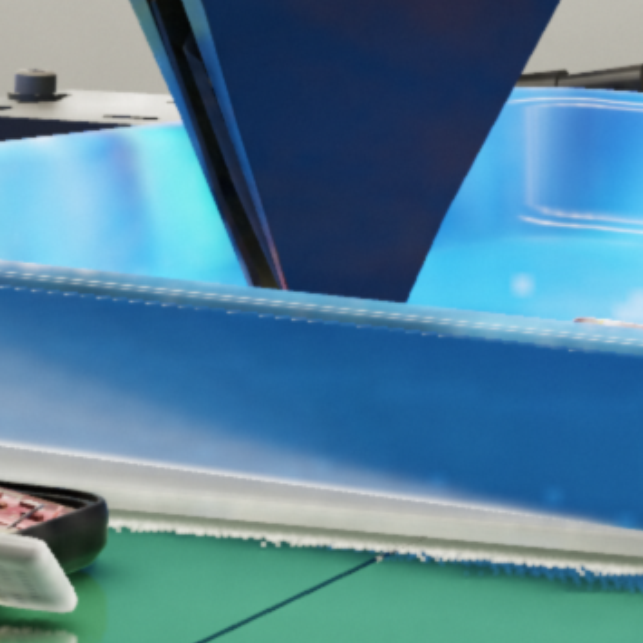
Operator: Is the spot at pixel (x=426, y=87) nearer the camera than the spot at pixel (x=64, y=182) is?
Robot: yes
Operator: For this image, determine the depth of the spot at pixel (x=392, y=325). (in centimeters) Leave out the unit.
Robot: 71.3
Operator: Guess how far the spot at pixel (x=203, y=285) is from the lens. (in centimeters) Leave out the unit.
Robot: 73.3
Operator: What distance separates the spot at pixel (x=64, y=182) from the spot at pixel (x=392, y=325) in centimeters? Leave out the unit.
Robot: 22.9
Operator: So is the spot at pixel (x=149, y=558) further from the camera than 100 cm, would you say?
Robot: no
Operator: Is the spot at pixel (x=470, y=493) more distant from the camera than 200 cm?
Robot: no
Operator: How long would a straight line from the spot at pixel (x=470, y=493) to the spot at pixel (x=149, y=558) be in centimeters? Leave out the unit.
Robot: 4.9
